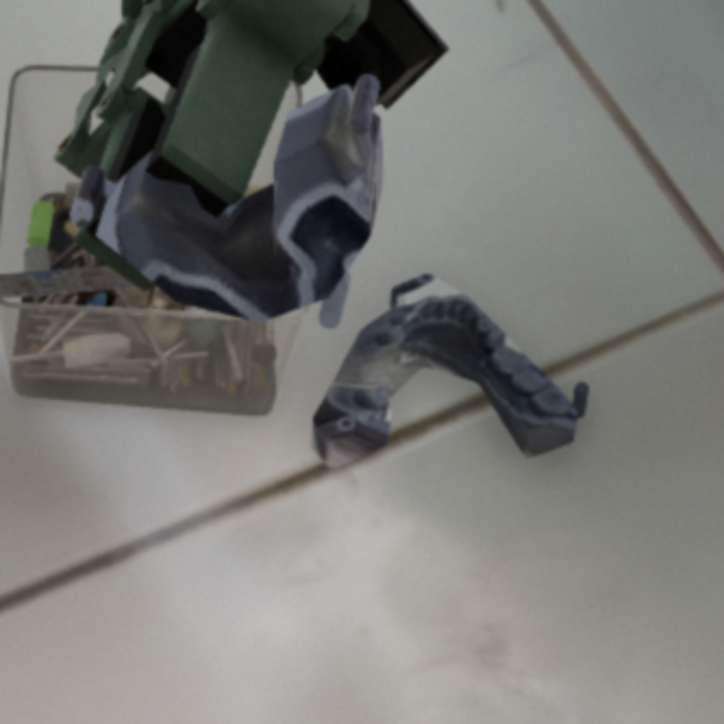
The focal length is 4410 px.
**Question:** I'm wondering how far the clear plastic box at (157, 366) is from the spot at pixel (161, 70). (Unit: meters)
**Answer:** 0.237 metres

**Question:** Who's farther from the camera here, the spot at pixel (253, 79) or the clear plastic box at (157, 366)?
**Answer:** the clear plastic box at (157, 366)

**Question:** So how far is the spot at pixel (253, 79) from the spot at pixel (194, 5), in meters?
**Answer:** 0.054 metres

